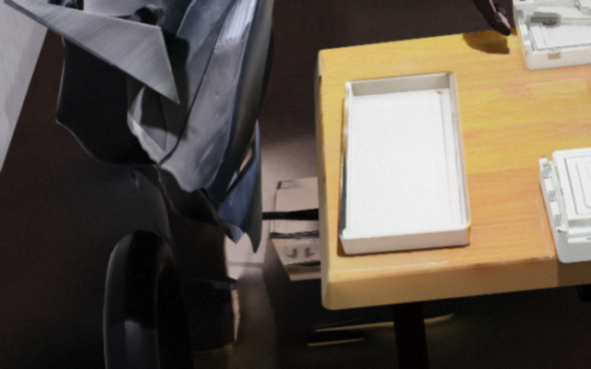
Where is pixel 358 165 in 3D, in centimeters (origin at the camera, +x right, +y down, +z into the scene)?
(10.1, -3.0, 243.8)

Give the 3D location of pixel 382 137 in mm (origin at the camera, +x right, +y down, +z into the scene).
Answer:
(143, -76, 2503)

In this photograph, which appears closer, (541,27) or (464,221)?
(464,221)

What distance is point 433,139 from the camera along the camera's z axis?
2477 mm

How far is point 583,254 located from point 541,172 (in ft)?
0.621

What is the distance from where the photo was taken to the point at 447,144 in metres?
2.458

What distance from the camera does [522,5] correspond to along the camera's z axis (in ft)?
9.180

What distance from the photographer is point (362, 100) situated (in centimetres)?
262.1

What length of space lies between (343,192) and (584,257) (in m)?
0.388

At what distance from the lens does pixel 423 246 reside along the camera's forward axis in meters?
2.221

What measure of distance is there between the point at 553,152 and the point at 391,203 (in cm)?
25.6

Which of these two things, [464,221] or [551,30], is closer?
[464,221]

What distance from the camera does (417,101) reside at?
2.590m

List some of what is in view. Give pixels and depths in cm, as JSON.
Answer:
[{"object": "empty white tray", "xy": [421, 121], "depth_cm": 253.3}, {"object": "rectangular panel", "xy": [575, 247], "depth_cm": 213.4}]

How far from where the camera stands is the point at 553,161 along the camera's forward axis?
90.22 inches

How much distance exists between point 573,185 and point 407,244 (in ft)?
0.838

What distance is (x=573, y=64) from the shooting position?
2632 millimetres

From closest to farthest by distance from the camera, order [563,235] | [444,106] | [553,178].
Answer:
[563,235] < [553,178] < [444,106]
